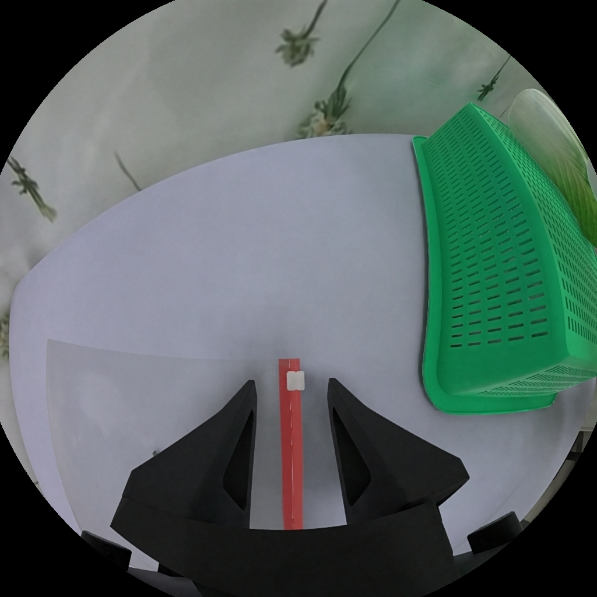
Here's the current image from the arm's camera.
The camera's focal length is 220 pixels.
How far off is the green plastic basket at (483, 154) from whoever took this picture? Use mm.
Depth: 117 mm.

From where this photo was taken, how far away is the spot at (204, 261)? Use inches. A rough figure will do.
It's roughly 6 in from the lens.

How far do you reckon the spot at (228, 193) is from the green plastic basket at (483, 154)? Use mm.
My estimate is 236 mm.

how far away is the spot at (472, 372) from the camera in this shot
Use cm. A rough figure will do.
The depth is 11 cm.

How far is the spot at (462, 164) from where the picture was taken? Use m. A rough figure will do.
0.15 m from the camera.

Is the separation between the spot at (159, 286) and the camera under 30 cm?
yes

